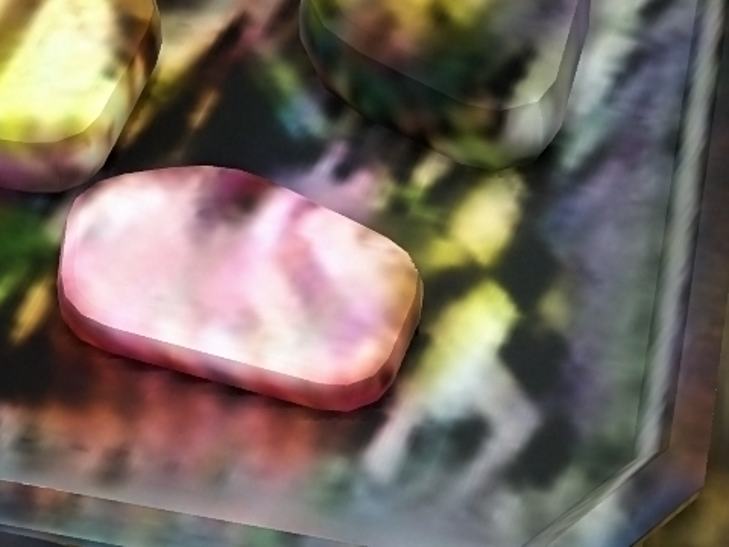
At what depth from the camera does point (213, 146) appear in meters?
0.963

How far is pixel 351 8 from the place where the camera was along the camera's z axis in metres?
0.962

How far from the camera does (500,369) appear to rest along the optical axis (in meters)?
0.896

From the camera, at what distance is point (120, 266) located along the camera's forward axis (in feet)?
2.978

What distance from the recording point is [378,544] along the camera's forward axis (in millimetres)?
850

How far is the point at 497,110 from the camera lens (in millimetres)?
934

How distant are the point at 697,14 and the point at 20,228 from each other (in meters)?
0.227

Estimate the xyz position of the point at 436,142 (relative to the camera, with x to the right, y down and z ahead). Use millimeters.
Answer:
(22, -39, 950)

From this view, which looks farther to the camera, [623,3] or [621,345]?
[623,3]

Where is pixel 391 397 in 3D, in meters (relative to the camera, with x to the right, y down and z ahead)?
(0.007, 0.035, 0.889)

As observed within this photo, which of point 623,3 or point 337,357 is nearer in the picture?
point 337,357

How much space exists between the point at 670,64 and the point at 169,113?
15.6 centimetres

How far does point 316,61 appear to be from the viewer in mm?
968

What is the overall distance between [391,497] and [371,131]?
5.83 inches

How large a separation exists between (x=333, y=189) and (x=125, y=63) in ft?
0.242

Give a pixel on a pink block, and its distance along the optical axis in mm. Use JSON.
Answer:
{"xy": [198, 283], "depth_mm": 903}

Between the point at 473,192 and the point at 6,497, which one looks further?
the point at 473,192

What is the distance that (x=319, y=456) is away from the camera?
873 millimetres
